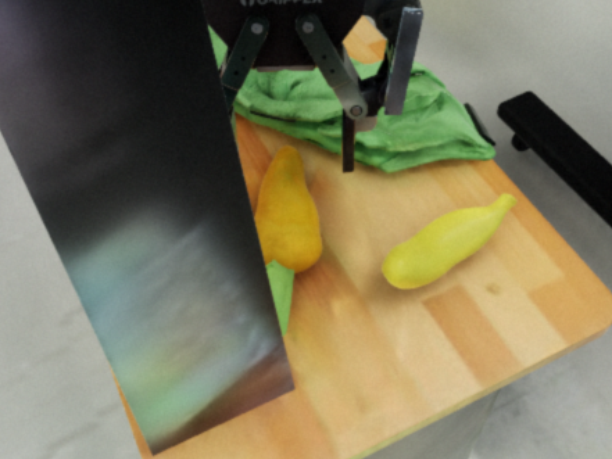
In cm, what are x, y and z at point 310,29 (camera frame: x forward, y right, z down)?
(36.0, 0.2, -10.0)

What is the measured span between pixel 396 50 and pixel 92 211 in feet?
0.660

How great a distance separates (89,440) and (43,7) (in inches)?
35.85

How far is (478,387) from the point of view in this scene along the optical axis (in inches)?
16.08

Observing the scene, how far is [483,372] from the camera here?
414 millimetres

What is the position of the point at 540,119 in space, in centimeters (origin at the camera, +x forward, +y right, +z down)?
(118.3, 38.2, -17.9)

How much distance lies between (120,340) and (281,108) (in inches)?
10.68

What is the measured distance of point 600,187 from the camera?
1.096 m

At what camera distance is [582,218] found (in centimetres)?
118.7

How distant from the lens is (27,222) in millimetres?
1210

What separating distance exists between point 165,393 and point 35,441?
74.2cm

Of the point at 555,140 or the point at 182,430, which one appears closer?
the point at 182,430

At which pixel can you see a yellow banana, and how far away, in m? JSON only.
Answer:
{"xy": [403, 261], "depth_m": 0.410}

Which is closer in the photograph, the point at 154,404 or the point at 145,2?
the point at 145,2

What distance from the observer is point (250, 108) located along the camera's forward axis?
0.528m

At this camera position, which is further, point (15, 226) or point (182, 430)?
point (15, 226)

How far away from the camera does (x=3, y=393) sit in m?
1.027

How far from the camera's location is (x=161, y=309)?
0.290 metres
